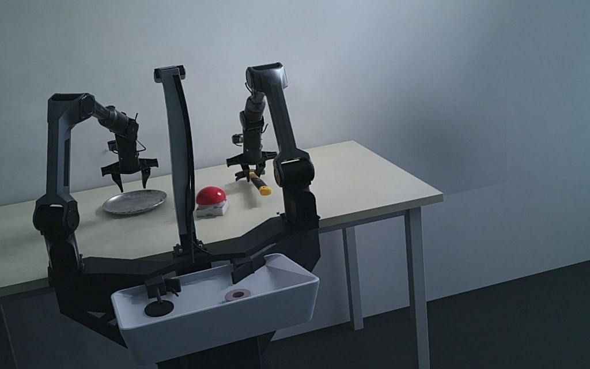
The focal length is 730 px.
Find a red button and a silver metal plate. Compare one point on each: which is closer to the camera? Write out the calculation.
Red button: at (216, 205), depth ≈ 212.5 cm
Silver metal plate: at (155, 198), depth ≈ 234.0 cm
Depths: 212.5 < 234.0
Closer: red button
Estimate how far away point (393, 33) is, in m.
2.687
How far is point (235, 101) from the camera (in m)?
2.577
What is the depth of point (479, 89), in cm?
285.8
